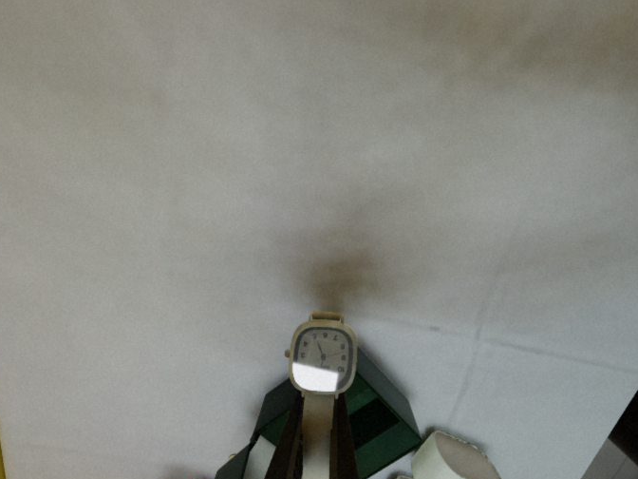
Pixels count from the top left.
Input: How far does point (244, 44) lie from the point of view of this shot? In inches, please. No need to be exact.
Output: 6 in
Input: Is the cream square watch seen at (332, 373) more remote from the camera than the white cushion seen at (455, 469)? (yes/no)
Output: No
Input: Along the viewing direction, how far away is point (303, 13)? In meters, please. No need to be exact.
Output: 0.15 m
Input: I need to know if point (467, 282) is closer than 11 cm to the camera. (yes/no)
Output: No
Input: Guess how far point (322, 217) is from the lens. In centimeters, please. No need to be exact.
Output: 18 cm
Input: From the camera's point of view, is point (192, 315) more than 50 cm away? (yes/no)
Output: No
